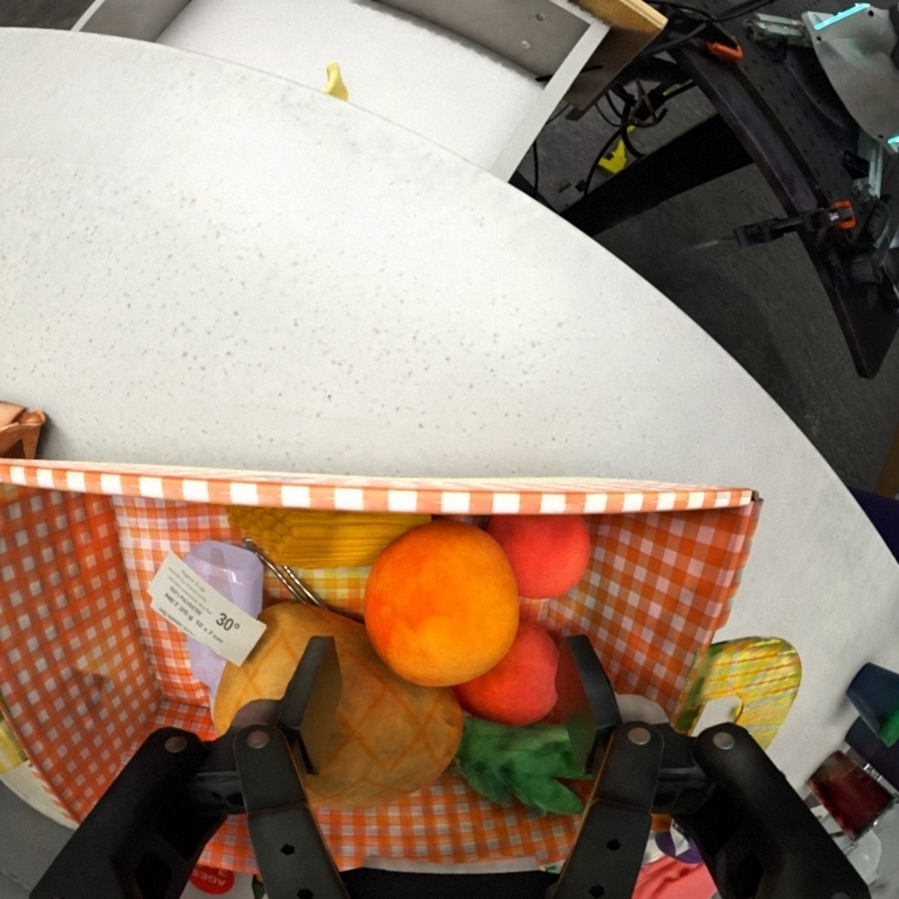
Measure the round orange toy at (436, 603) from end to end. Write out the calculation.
Physical size ≈ 5.1 cm
Opposite edges: (363, 603), (518, 603)
Size in the image = 518 - 363 = 155 px
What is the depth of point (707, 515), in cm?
11.9
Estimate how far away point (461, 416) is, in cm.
18.8
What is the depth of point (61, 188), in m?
0.13
